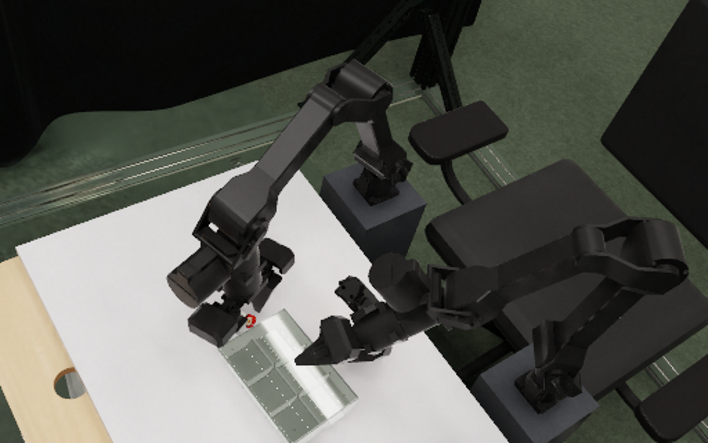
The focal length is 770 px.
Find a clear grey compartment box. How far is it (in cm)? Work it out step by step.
Pixel: (320, 391)
Edge pixels: (251, 328), (326, 427)
Apparent size = √((326 − 251)² + (427 − 328)²) = 124 px
True size ≈ 18.2 cm
Distance = focal length × true size ÷ apparent size = 770 × 18.2 ÷ 124 = 113.0 cm
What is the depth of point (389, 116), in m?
2.430
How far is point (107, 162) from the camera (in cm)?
211.1
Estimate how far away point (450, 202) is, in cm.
226.1
